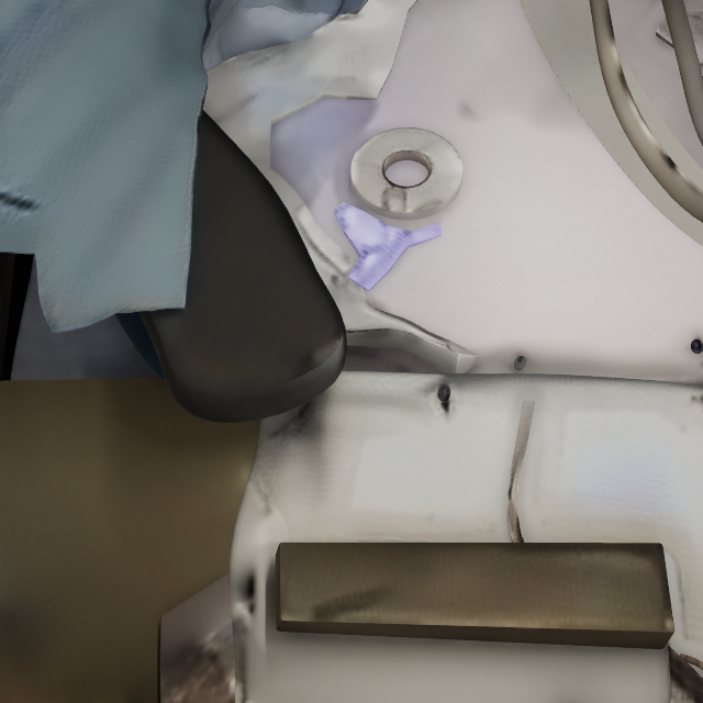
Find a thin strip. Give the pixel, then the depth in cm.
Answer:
[516,527], 157.5 cm

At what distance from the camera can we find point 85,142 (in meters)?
1.636

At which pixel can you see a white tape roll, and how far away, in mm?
(367, 189), 1805 mm

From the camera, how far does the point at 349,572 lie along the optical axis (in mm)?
1527

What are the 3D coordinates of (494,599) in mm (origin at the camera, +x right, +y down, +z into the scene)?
(98, 170, 1514)

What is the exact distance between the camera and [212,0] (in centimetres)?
181.5

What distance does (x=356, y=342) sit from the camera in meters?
1.735

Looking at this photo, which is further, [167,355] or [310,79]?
[310,79]

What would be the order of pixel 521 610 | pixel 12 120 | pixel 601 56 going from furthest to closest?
pixel 12 120, pixel 521 610, pixel 601 56

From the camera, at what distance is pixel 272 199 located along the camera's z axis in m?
1.614

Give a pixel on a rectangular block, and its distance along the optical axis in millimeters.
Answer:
(378, 578), 1524 millimeters

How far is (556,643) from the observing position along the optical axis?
60.12 inches

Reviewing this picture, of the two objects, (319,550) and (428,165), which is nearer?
(319,550)

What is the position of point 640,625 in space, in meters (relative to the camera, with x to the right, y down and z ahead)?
(0.196, 0.186, 1.500)

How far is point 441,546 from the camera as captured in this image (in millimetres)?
1536

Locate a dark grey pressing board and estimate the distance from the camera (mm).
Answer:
(267, 364), 1525 mm

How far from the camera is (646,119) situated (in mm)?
1851

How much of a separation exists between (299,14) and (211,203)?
0.329 m

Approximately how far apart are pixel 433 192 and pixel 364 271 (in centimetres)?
9.1

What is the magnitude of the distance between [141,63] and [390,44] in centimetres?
30.4

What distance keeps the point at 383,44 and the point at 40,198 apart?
1.370 feet
